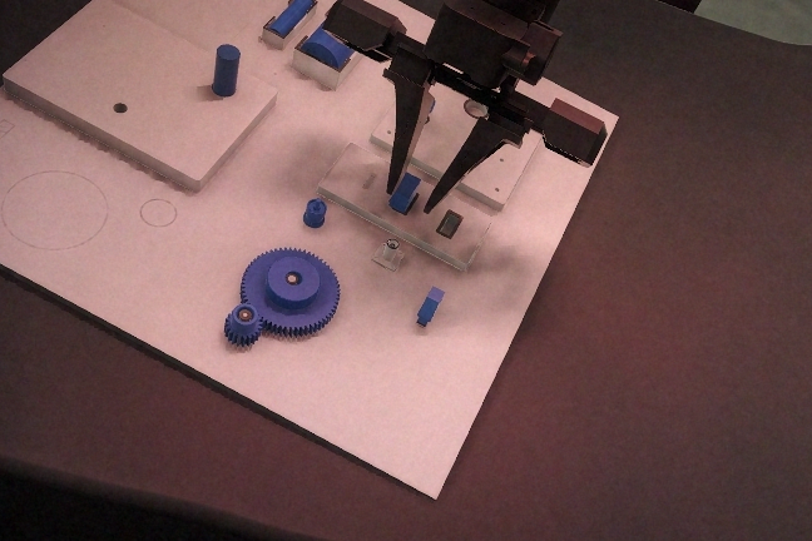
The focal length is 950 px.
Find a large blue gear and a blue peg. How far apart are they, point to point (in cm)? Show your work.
Large blue gear: pixel (290, 314), depth ≈ 59.1 cm
Blue peg: pixel (231, 54), depth ≈ 64.6 cm
Offset in the image plane ≈ 18.1 cm
Depth offset = 64.6 - 59.1 = 5.5 cm
Distance = sqrt(offset in the image plane^2 + depth offset^2) = sqrt(18.1^2 + 5.5^2) = 18.9 cm
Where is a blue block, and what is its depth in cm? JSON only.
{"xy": [429, 312], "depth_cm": 61.3}
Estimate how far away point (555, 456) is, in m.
0.607
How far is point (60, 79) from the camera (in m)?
0.639
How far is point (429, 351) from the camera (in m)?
0.616
